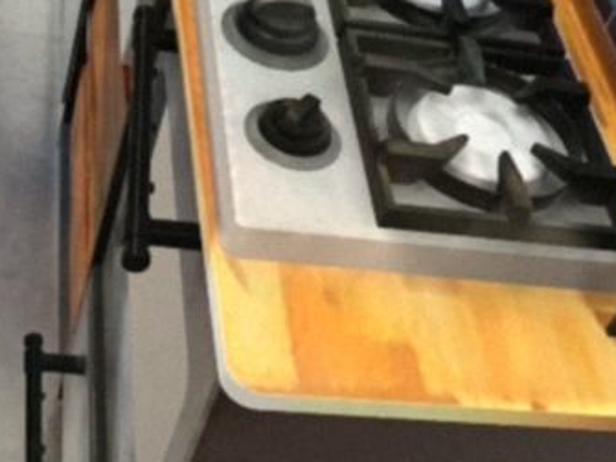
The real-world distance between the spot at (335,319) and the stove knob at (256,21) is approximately 18 cm.
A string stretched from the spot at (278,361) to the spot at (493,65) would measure 24 cm.
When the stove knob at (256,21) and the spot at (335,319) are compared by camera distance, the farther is the stove knob at (256,21).
